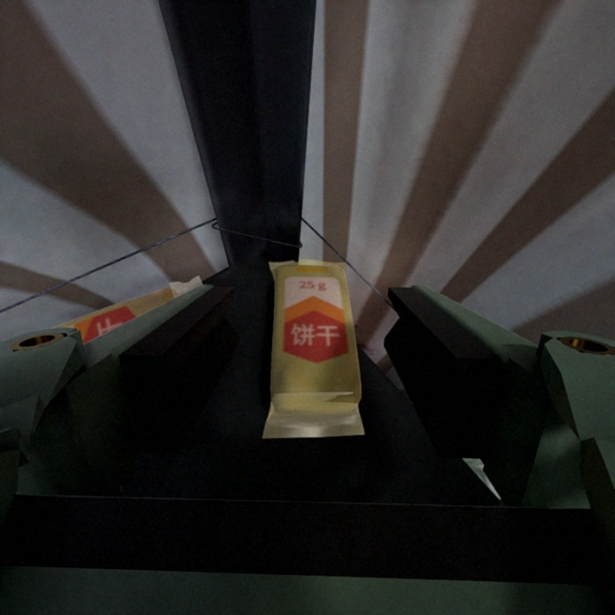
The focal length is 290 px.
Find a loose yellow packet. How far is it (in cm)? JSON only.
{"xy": [305, 364], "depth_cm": 12.0}
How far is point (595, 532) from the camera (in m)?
0.021
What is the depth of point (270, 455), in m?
0.126
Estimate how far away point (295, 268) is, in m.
0.144
